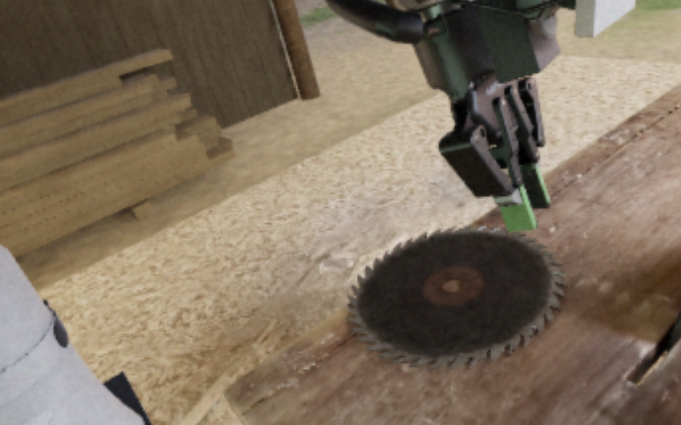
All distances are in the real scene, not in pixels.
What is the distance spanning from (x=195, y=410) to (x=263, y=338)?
11.44 inches

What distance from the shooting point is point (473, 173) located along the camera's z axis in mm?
375

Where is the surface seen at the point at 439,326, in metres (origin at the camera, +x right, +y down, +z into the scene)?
(0.119, 0.131, 0.637)

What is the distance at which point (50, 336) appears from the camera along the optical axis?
1.699 feet

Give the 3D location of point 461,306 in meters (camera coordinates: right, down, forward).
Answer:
(0.149, 0.113, 0.655)

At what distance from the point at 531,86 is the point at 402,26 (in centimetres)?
15.2

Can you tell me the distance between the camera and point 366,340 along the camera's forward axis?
0.65 metres

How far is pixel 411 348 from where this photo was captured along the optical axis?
2.033 feet

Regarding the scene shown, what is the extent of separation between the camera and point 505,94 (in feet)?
1.31

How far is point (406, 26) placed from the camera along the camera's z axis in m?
0.34

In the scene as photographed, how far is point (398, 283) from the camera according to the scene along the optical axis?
730mm

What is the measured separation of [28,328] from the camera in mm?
499

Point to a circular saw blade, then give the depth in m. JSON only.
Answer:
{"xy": [495, 292], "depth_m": 0.659}
